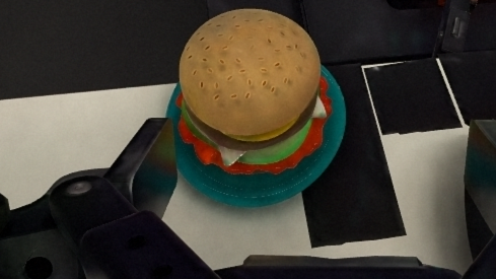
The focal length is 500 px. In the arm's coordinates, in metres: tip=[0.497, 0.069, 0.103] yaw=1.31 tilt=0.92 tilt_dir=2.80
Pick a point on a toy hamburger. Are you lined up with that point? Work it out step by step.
Toy hamburger: pixel (258, 87)
Going straight down, the gripper lands at: (289, 233)
Gap right in the image ≈ -0.021 m
Gap up in the image ≈ 0.042 m
Image right, in the arm's axes = (cos(yaw), sin(yaw)) = (cos(1.31), sin(1.31)) = (0.258, 0.966)
Image up, in the arm's axes = (-sin(yaw), cos(yaw)) = (-0.966, 0.258)
Move = gap right × image right + gap up × image up = -0.021 × (0.258, 0.966) + 0.042 × (-0.966, 0.258) = (-0.046, -0.009) m
New position = tip + move = (0.497, 0.069) + (-0.046, -0.009) = (0.451, 0.060) m
Distance to move = √((-0.046)² + (-0.009)²) = 0.047 m
Lined up (within 0.02 m)? 0.047 ≥ 0.02, so no
